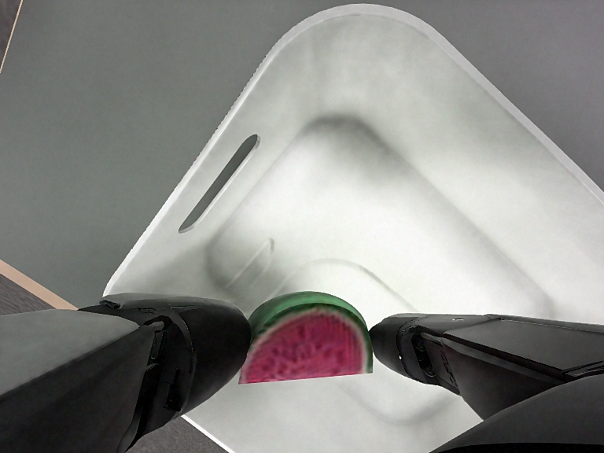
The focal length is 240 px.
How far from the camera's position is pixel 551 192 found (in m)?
0.104

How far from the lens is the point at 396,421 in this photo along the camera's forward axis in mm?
231

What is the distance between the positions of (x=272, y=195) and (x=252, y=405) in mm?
149

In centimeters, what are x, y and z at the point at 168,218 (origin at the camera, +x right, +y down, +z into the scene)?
(-6.2, -0.4, 11.1)

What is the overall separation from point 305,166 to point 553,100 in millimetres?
177

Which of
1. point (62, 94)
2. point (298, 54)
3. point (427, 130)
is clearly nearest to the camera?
point (298, 54)

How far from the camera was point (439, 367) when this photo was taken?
6.3 cm

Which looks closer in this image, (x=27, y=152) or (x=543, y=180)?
(x=543, y=180)

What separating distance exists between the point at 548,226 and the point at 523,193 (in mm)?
26

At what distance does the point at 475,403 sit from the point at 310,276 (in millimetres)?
163

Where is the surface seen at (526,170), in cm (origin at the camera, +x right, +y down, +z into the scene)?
(9.8, -2.4, 10.4)

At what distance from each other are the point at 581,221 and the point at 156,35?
278mm

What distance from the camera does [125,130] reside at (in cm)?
19.4

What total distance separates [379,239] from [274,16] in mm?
180

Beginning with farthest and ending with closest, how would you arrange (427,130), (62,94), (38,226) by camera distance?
(38,226) → (62,94) → (427,130)

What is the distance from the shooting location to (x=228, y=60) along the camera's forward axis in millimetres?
176

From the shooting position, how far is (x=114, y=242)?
0.715 feet

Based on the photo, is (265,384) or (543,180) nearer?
(543,180)

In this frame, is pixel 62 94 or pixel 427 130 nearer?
pixel 427 130

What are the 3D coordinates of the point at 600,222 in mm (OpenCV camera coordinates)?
(123, -2, 99)

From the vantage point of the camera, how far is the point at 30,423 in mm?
25

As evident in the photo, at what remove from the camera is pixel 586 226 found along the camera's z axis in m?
0.106

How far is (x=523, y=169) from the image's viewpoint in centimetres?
10.5
